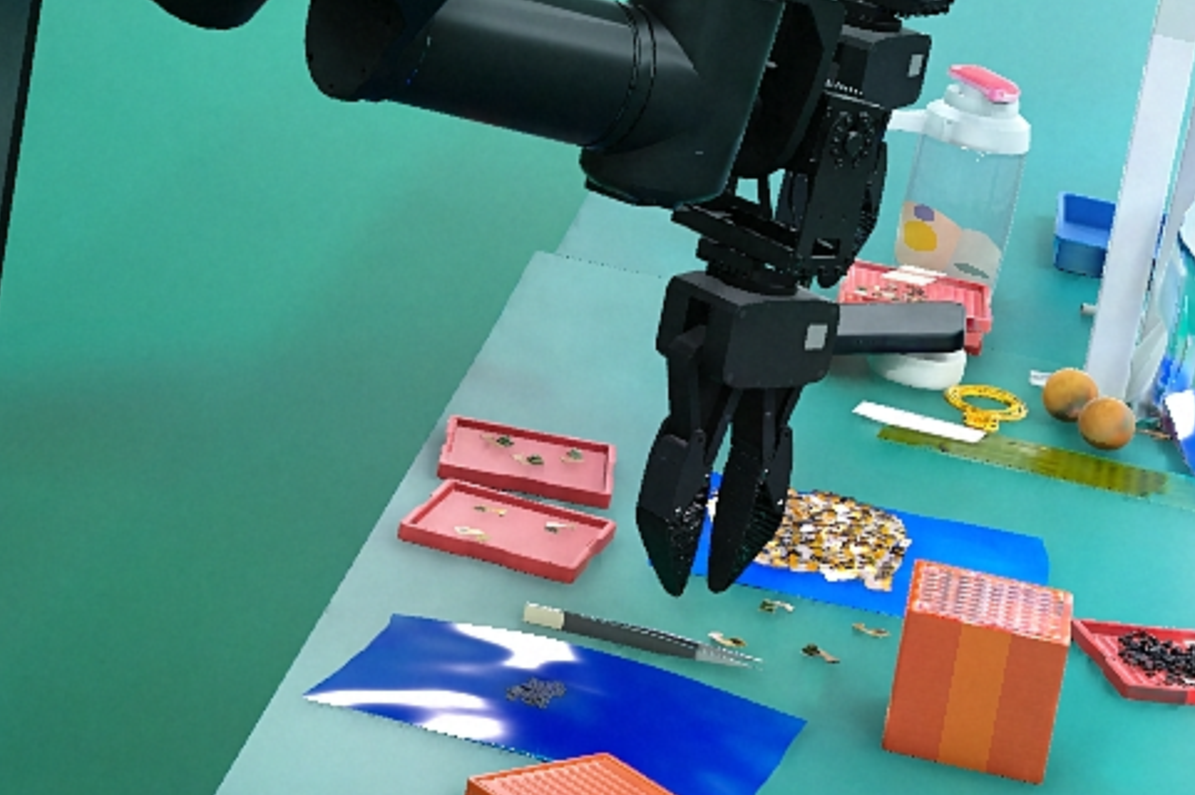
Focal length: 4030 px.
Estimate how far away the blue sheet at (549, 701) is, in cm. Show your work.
Actual size ≈ 22.1 cm
Opposite edges: (363, 648), (777, 766)
Size in pixels = √((777 − 363)² + (766 − 648)²) = 430 px
Distance from the camera = focal length × actual size / size in pixels = 4030 × 22.1 / 430 = 207.1 cm
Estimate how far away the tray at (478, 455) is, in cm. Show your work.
Actual size ≈ 10.2 cm
Opposite edges: (442, 445), (613, 478)
Size in pixels = √((613 − 442)² + (478 − 445)²) = 174 px
Distance from the camera = focal length × actual size / size in pixels = 4030 × 10.2 / 174 = 236.2 cm
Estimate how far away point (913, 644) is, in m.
2.042
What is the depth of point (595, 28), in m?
1.969
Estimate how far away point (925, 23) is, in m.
3.961
